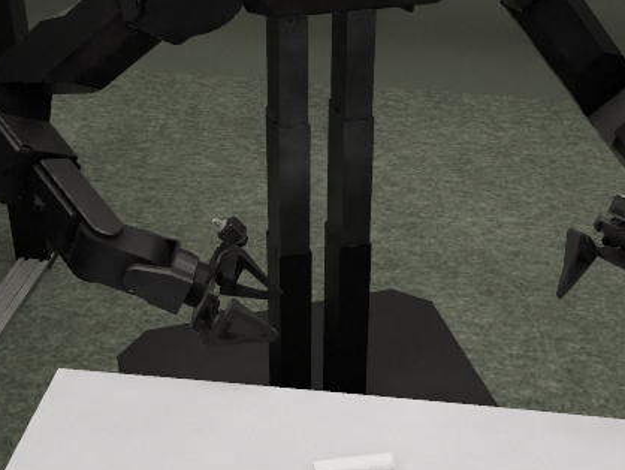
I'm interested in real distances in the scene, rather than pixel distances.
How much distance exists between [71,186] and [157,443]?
331mm

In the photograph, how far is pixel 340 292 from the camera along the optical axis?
1.717 metres

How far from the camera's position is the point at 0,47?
236.7cm

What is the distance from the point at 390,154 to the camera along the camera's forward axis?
3.160 m

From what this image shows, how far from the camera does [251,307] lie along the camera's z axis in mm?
2545

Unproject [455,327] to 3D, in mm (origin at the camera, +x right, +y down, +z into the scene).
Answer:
(320, 206, 2486)

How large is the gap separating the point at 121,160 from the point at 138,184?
14.5 centimetres

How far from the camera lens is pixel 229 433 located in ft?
4.255

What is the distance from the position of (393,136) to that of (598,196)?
2.066ft

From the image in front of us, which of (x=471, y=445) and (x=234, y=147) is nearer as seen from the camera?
(x=471, y=445)

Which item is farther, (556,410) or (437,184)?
(437,184)

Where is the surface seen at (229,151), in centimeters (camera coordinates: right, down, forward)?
(-23.4, -23.4, 316.8)

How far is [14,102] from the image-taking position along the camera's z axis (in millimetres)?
1451

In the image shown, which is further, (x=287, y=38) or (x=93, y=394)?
(x=287, y=38)

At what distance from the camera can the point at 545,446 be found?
4.189ft

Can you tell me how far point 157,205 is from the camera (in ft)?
9.575

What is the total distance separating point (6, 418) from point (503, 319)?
3.566 ft

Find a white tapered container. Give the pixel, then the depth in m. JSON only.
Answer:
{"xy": [325, 467], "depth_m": 1.223}
